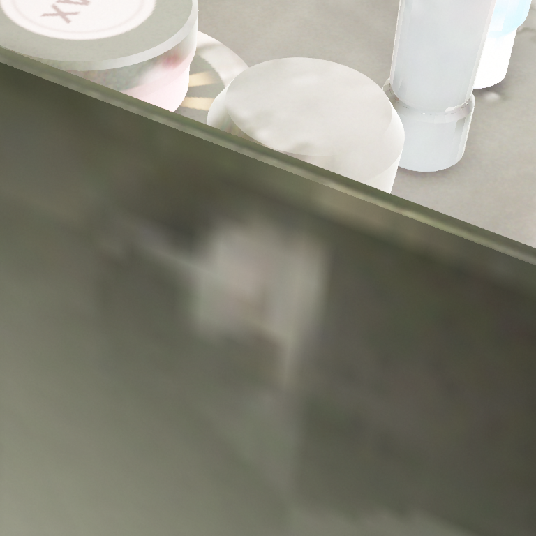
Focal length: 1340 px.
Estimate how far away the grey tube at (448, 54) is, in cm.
36.5
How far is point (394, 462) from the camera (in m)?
0.32
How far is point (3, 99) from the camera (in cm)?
30.8
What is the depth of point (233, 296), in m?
0.31
